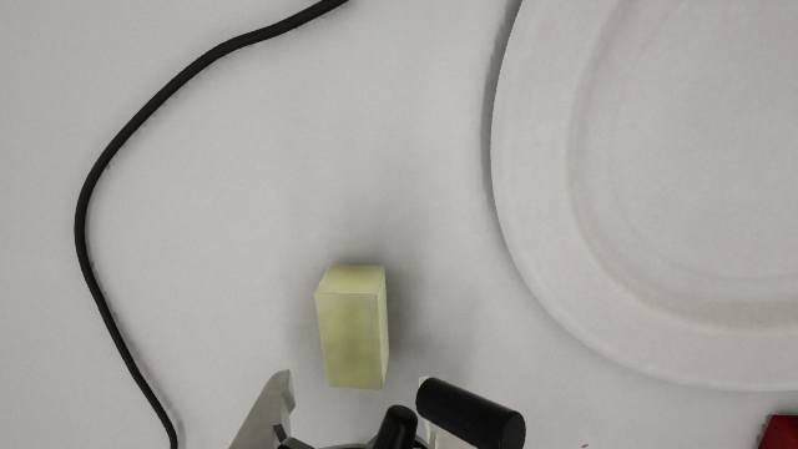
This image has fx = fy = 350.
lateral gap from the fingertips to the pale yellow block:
Left 4 mm.
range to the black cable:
112 mm.
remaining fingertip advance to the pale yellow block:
11 mm.
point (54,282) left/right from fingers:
Left 133 mm.
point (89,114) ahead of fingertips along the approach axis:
50 mm.
